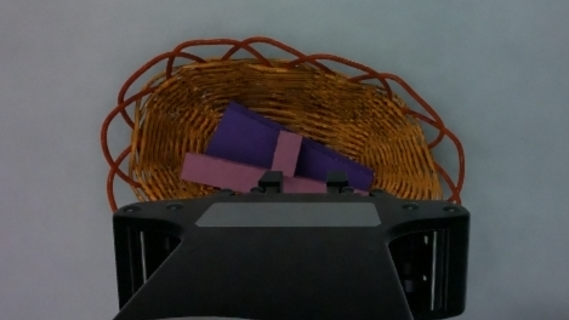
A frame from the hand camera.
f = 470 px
- Straight-line distance, pixel (546, 80) to the orange basket at (379, 121) in meters? Leave out the unit.
= 0.107
- Straight-line distance, pixel (421, 3) to pixel (563, 64) in meters? Leave out the unit.
= 0.094
- Straight-line distance, pixel (397, 0) to pixel (0, 5) in meters? Leave out the unit.
= 0.215
- Straight-line distance, pixel (495, 211) to pixel (63, 72) in meters? Leave out the unit.
= 0.260
- Please report the distance between the lens and the orange basket at (379, 121). Report lengths in meters. Leave out the unit.
= 0.253
- How far is pixel (397, 0) from me, looking through this camera in meters? Leave out the unit.
= 0.260
